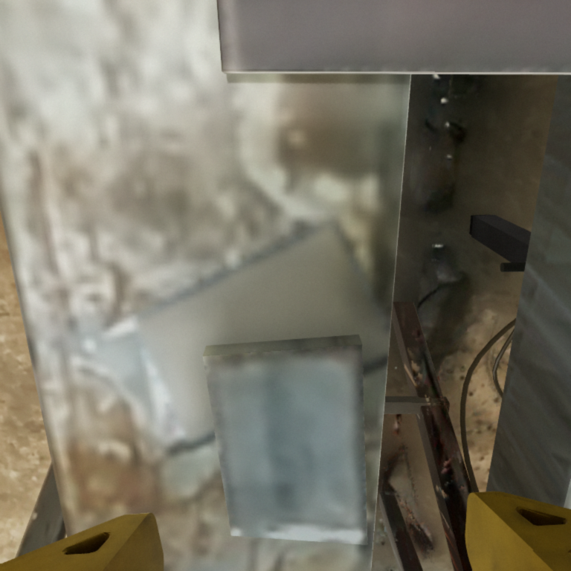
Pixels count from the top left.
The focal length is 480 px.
To reach the point at (x=352, y=533), how far do I go left or right, up or down, forward or back?
Answer: Right 1.0 centimetres / down 1.8 centimetres / forward 1.5 centimetres
tcp to the small gray plate at (x=285, y=480) along the approach axis, how far
Answer: 1.5 centimetres
How deep is the point at (x=235, y=469) relative to the fingertips, in the gripper's pointing direction?
Answer: 1.5 centimetres
What's the remaining forward stroke to the point at (x=336, y=511)?
Answer: 1.5 centimetres
The point at (x=235, y=469) on the left side of the tool?
Answer: Yes
